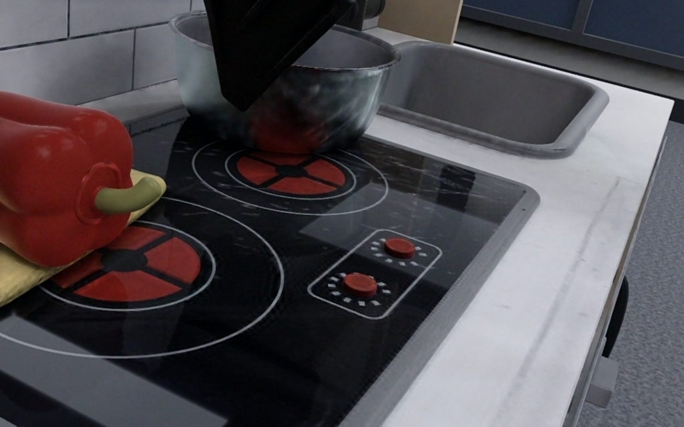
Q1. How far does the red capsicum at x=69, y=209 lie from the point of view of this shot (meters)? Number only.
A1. 0.220

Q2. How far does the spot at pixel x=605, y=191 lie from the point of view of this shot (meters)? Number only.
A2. 0.409

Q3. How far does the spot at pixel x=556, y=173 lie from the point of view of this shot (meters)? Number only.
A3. 0.423

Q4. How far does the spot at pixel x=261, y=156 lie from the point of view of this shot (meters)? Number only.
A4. 0.360

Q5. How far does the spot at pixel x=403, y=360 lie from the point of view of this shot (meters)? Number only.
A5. 0.228

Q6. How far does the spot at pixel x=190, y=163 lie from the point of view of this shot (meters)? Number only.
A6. 0.339

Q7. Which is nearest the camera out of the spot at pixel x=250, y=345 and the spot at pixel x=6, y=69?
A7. spot at pixel x=250, y=345

